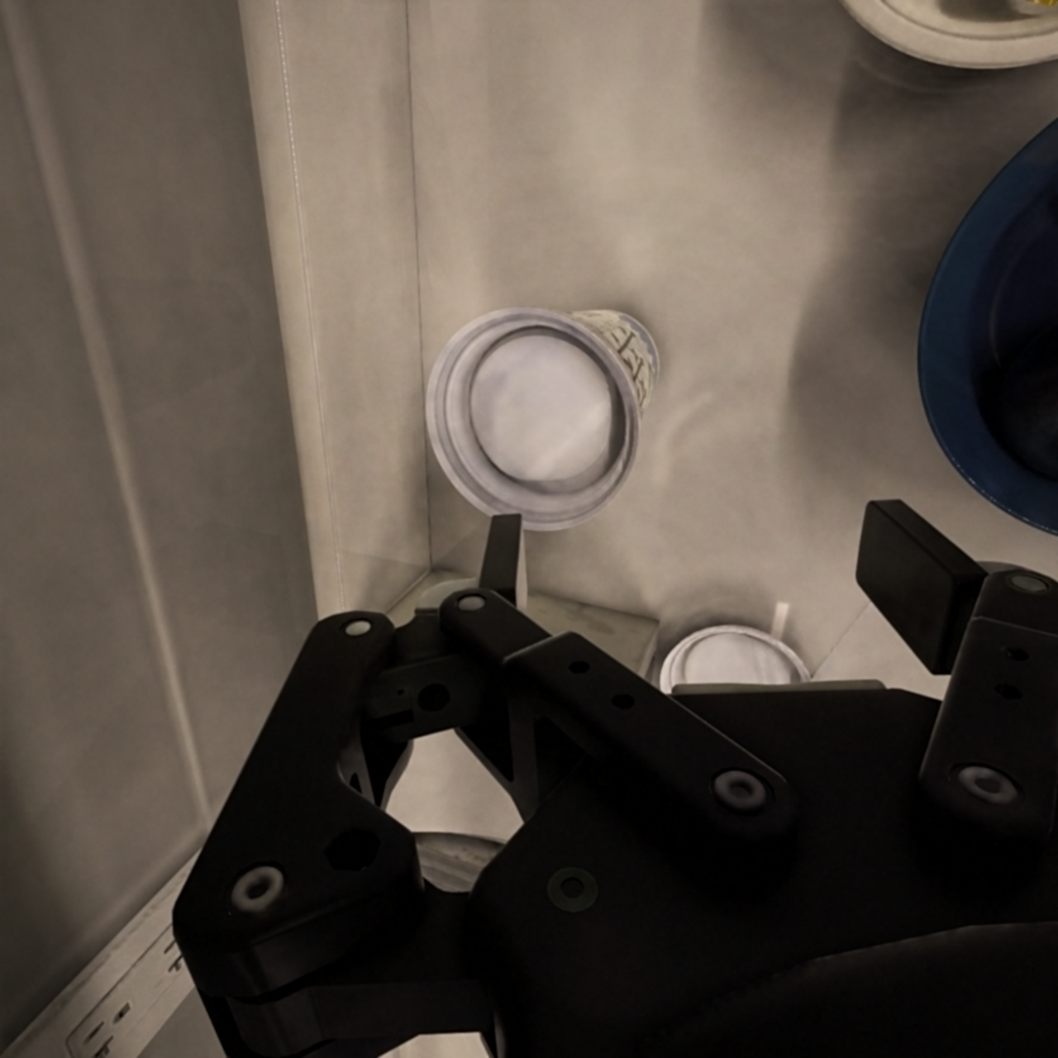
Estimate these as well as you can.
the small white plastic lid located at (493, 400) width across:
3.6 in
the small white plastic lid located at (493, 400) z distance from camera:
11.6 in
